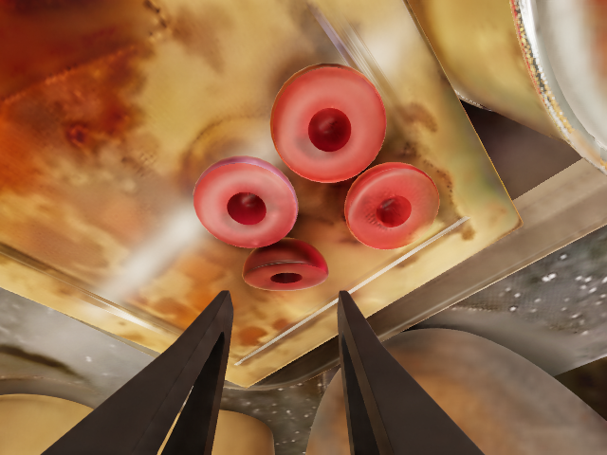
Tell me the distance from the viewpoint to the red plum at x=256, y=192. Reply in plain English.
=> The estimated depth of the red plum at x=256, y=192 from the camera is 3.8 in.
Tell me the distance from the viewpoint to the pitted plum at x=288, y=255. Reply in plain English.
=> The estimated depth of the pitted plum at x=288, y=255 from the camera is 4.2 in.
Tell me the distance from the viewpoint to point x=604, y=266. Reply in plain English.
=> The estimated depth of point x=604, y=266 from the camera is 7.5 in.
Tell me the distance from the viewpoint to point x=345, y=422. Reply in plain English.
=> The estimated depth of point x=345, y=422 from the camera is 6.2 in.
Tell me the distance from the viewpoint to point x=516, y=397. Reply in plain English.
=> The estimated depth of point x=516, y=397 from the camera is 5.4 in.
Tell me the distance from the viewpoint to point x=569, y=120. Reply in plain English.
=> The estimated depth of point x=569, y=120 from the camera is 2.2 in.
